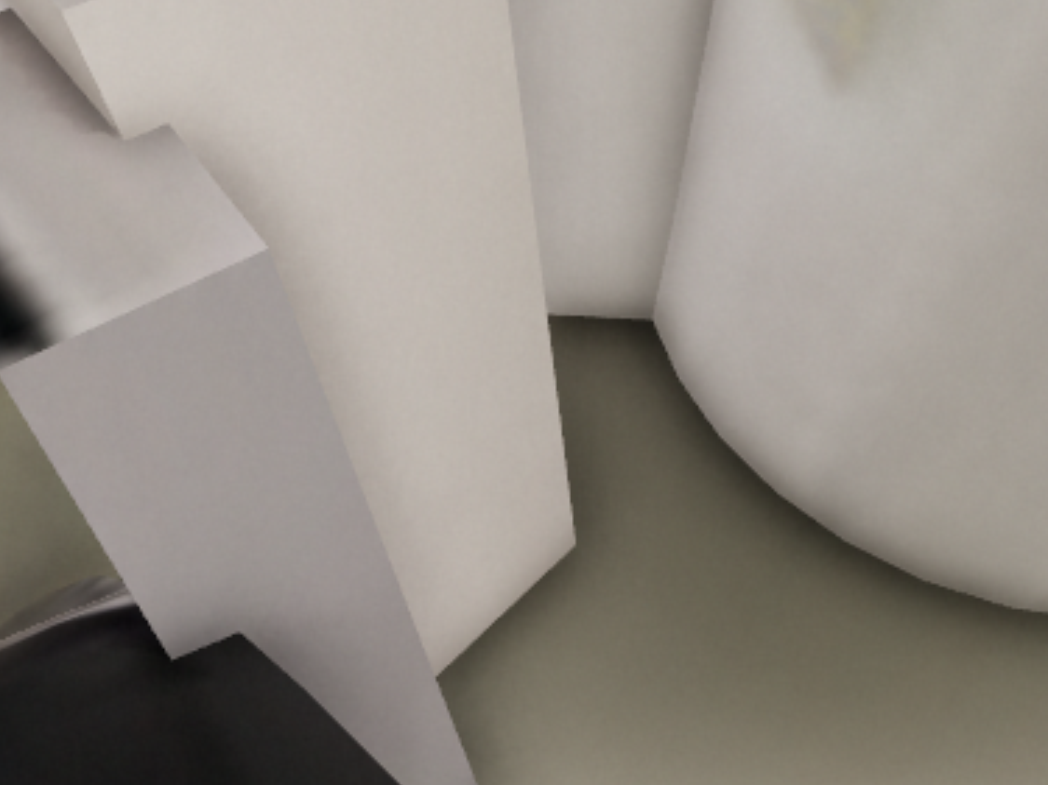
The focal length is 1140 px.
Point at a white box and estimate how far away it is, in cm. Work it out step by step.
Pixel: (107, 252)
Opposite edges: (70, 493), (312, 358)
Size in pixels = √((312 − 70)² + (493 − 358)²) = 277 px
True size ≈ 2.3 cm
Depth = focal length × true size ÷ size in pixels = 1140 × 2.3 ÷ 277 = 9.5 cm
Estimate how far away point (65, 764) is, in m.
0.097
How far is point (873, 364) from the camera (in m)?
0.140
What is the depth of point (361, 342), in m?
0.123
